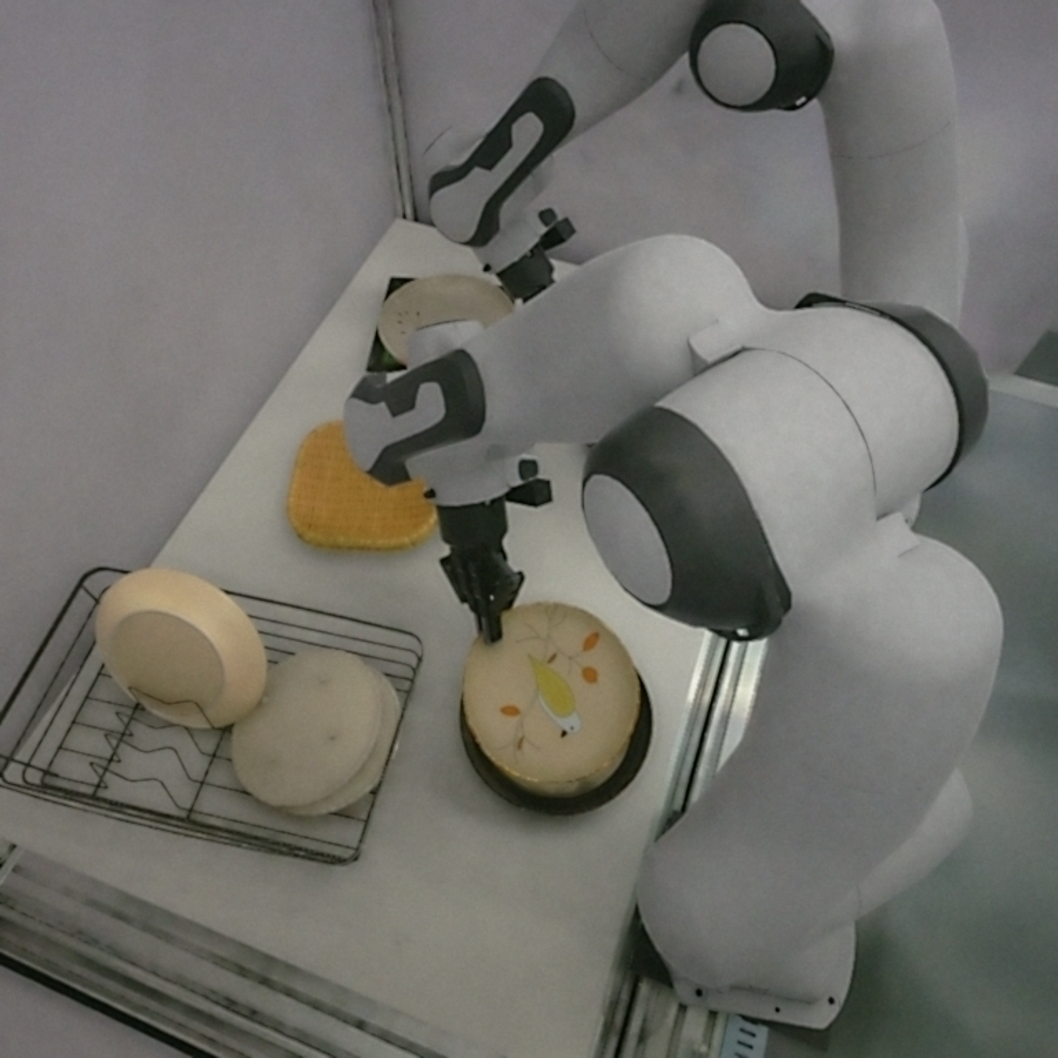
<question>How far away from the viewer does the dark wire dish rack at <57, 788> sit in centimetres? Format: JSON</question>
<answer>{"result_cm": 89.6}</answer>
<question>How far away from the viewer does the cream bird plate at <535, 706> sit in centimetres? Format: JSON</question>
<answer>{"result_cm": 91.9}</answer>
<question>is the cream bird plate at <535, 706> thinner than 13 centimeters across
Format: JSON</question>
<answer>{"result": false}</answer>
